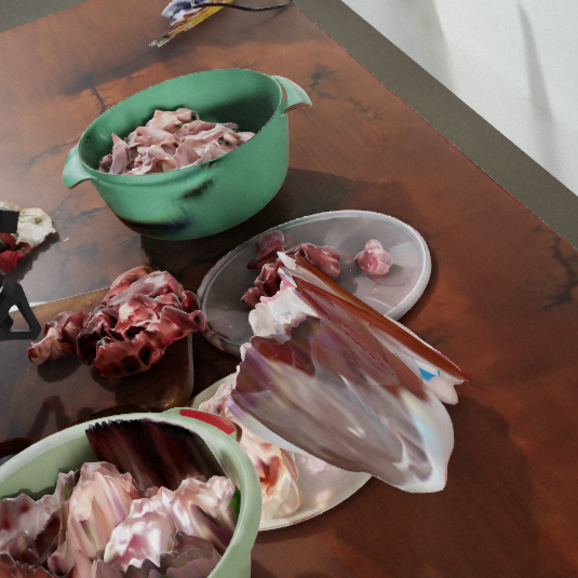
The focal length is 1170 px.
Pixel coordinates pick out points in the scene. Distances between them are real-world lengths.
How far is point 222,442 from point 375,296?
360 millimetres

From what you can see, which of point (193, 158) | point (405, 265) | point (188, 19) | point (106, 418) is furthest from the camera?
point (188, 19)

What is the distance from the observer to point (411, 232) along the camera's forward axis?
4.562 feet

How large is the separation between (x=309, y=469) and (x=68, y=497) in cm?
22.7

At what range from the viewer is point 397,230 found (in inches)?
55.43

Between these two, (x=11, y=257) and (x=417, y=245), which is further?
(x=11, y=257)

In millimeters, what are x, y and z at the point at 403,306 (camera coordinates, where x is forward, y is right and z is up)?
(1274, 125, -19)

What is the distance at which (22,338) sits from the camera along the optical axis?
1260 mm

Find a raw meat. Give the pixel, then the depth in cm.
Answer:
(95, 519), 97.3 cm

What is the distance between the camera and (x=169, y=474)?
105.2cm

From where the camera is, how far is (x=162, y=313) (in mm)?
1274

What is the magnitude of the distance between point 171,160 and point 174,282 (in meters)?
0.199

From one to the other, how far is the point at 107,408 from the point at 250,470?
0.314m

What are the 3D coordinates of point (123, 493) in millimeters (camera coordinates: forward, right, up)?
(989, -139, -172)

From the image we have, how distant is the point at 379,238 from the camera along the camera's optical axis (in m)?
1.404

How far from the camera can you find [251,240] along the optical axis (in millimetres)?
1469

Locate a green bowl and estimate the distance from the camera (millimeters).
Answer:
(211, 190), 1423 millimeters

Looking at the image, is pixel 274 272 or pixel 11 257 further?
pixel 11 257

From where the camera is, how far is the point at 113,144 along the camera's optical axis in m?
1.610
